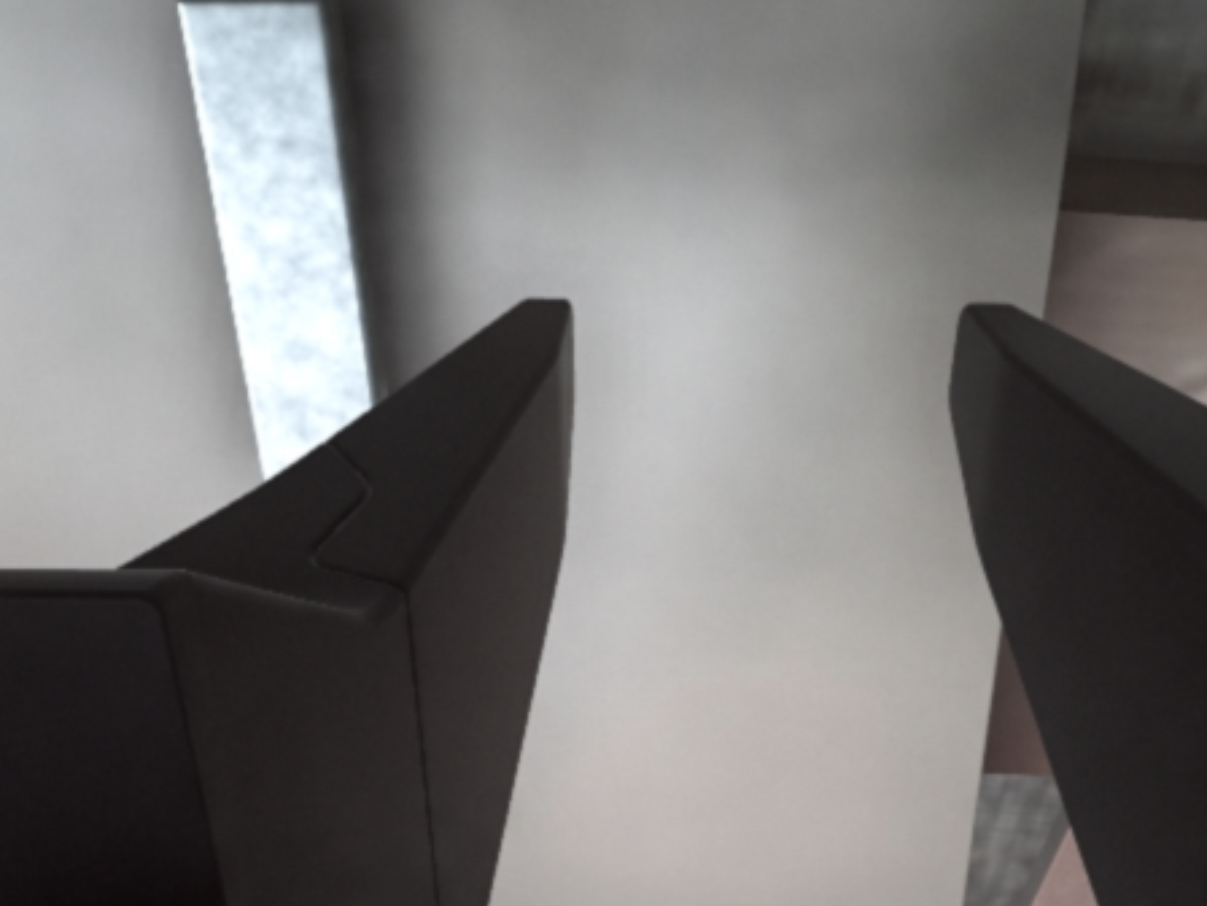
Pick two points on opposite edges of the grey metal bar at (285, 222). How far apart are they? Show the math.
True size ≈ 1.5 cm
Opposite edges: (218, 235), (365, 208)
Size in the image = sqrt((365 - 218)^2 + (235 - 208)^2) = 149 px
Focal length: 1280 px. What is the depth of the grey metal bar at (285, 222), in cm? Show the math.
Depth = focal length * true size / size in the image = 1280 * 1.5 / 149 = 12.9 cm
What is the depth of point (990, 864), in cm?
24.3
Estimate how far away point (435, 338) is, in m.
0.139
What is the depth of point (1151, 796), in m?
0.077
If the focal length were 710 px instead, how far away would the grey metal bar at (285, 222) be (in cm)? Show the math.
Depth = focal length * true size / size in the image = 710 * 1.5 / 149 = 7.1 cm
